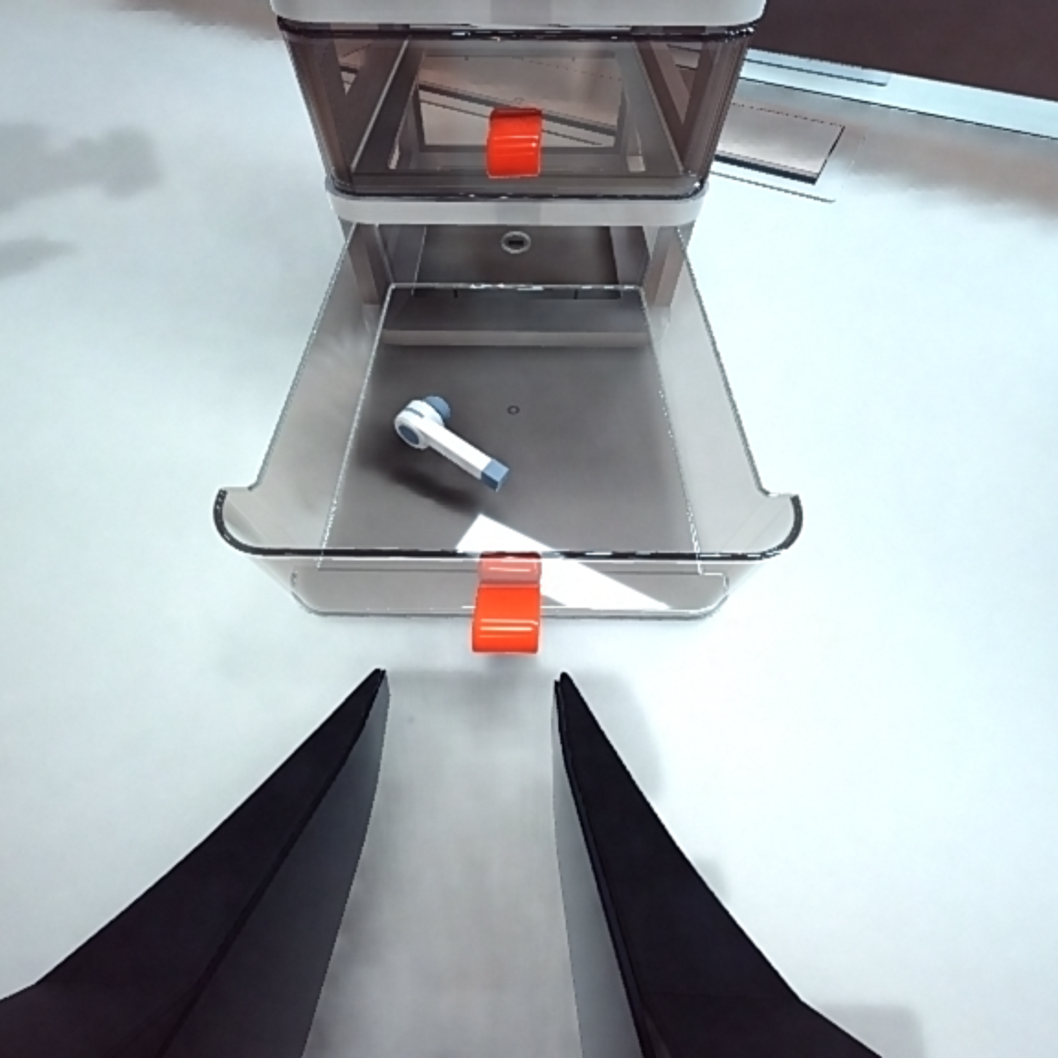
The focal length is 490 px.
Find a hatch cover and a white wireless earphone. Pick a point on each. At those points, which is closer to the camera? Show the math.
Hatch cover: at (812, 149), depth: about 30.7 cm
White wireless earphone: at (419, 419), depth: about 15.7 cm
Depths: 15.7 < 30.7
Answer: white wireless earphone
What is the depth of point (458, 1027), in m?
0.10
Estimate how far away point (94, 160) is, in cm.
29.7
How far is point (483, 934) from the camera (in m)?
0.11
